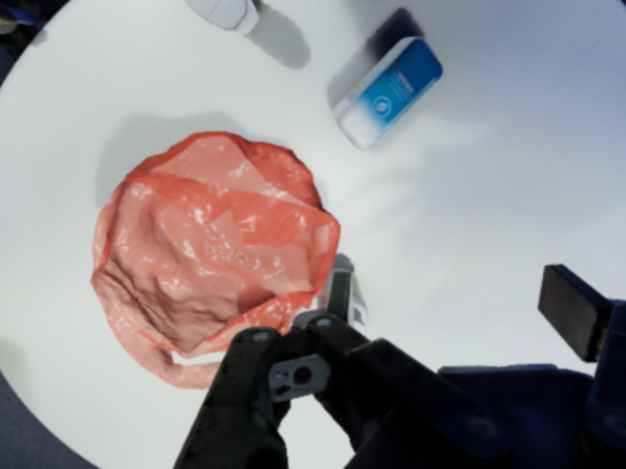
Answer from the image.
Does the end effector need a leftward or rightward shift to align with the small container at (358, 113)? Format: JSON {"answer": "left"}
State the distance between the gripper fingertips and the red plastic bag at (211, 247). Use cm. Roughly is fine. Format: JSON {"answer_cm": 32}
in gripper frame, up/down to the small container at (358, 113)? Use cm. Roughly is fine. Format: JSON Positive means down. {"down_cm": -6}
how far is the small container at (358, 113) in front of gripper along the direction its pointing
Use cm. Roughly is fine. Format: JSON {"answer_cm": 19}
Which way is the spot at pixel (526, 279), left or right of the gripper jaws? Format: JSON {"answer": "right"}
